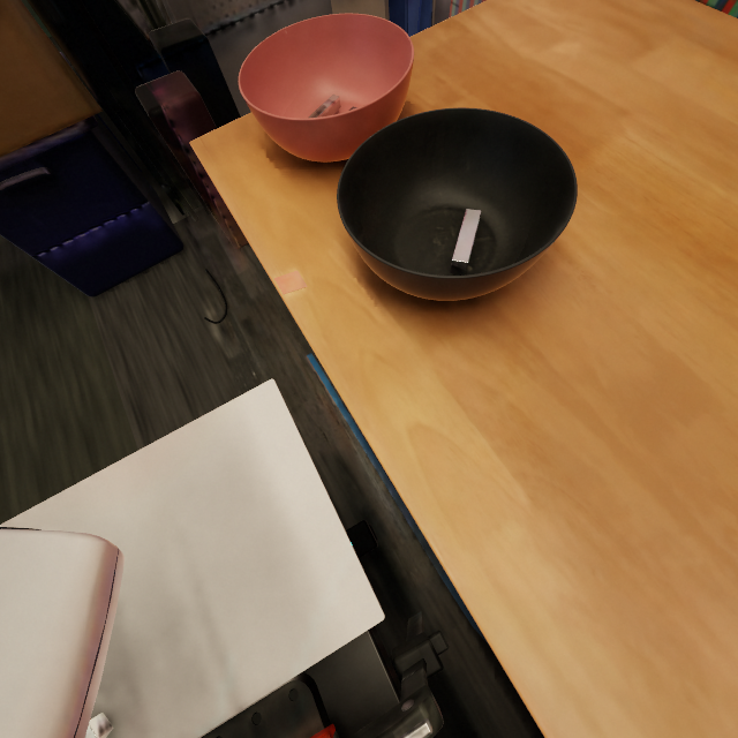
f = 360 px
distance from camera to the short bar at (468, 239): 0.294 meters
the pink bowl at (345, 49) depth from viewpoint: 0.392 meters
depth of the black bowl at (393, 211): 0.331 meters
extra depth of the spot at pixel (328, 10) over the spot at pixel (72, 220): 0.209 meters
